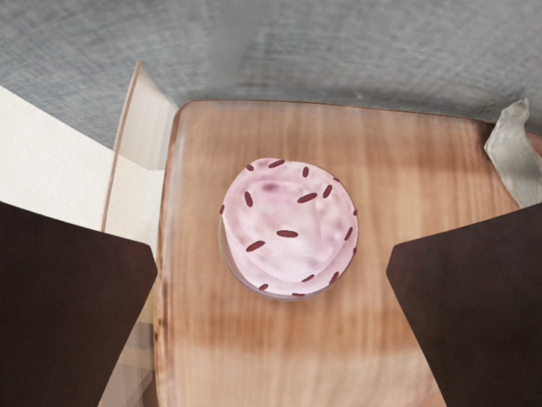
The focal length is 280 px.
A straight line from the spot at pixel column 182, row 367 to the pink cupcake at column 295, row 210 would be 9.5 centimetres long.
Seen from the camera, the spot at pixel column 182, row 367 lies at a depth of 10.9 centimetres.
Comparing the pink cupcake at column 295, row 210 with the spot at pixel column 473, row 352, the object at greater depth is the pink cupcake at column 295, row 210.
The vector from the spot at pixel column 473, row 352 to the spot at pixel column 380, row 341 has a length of 8.1 centimetres.
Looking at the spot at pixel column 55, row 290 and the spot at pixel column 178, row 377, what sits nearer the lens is the spot at pixel column 55, row 290.
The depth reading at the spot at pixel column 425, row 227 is 12.2 centimetres.
